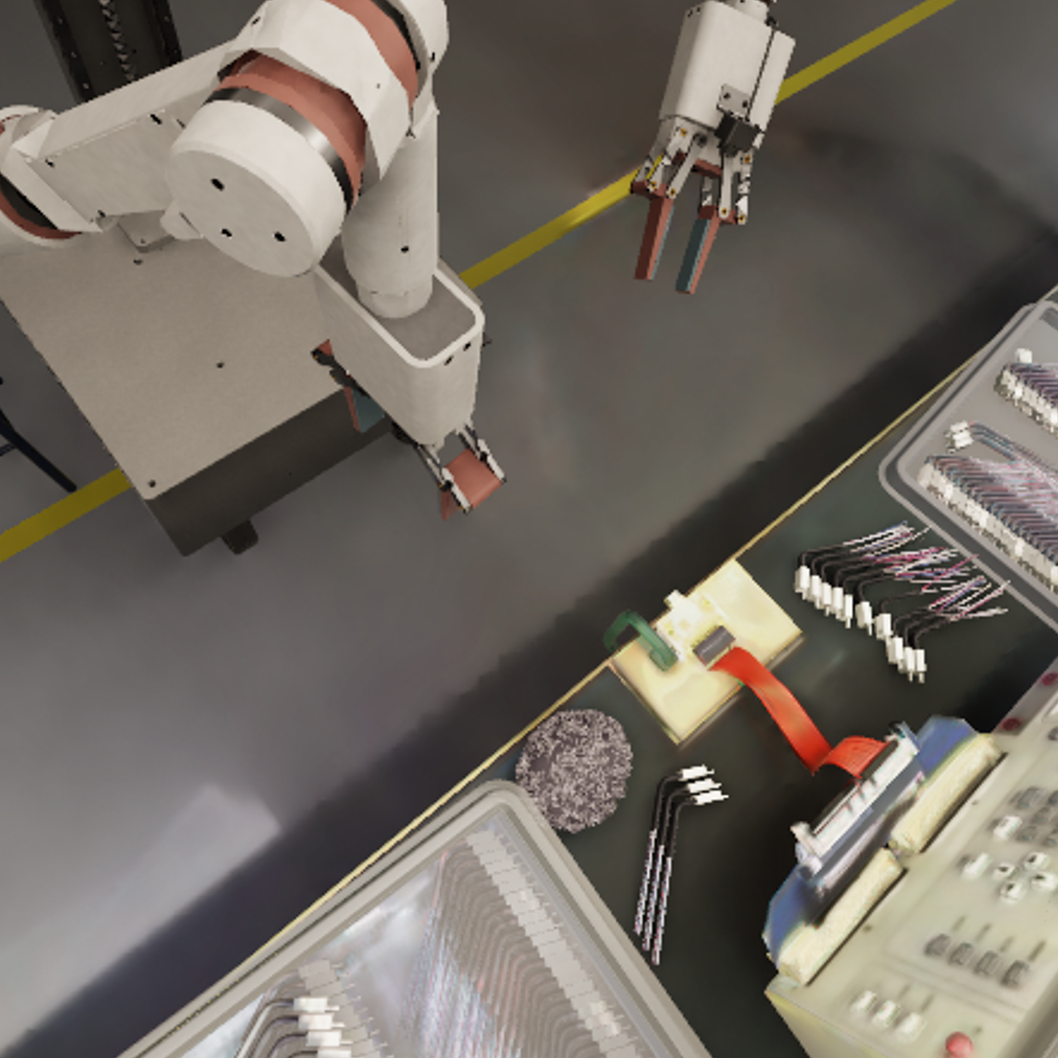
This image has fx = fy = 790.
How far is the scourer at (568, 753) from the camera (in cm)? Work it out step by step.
Actual span: about 7.6 cm
Edge pixels: (544, 721), (612, 811)
Span in pixels = sqrt((612 - 544)^2 + (811 - 721)^2) = 113 px
Depth = focal length * actual span / span in pixels = 790 * 7.6 / 113 = 53.1 cm
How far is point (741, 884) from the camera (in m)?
0.563
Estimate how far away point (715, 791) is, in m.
0.576
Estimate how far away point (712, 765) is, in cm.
59.5
